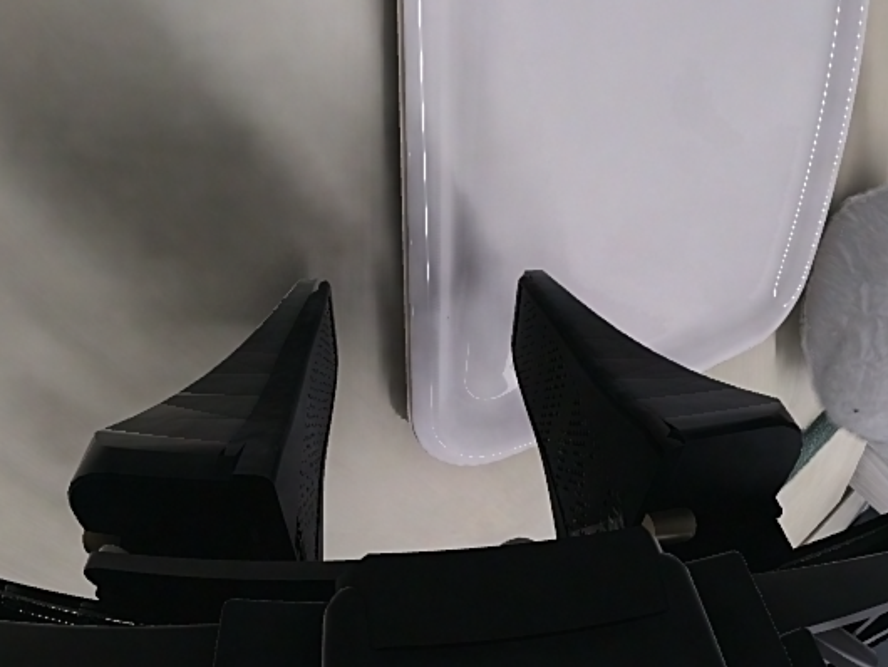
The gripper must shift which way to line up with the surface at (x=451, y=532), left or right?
Right.
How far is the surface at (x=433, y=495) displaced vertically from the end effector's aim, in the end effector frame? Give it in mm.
96mm down.
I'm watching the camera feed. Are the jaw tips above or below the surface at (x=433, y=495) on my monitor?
Above.
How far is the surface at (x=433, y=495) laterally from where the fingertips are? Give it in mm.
3mm right.
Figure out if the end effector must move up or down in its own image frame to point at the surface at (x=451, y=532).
Down.
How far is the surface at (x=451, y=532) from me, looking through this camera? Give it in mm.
209mm.
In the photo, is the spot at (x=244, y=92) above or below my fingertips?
Above.
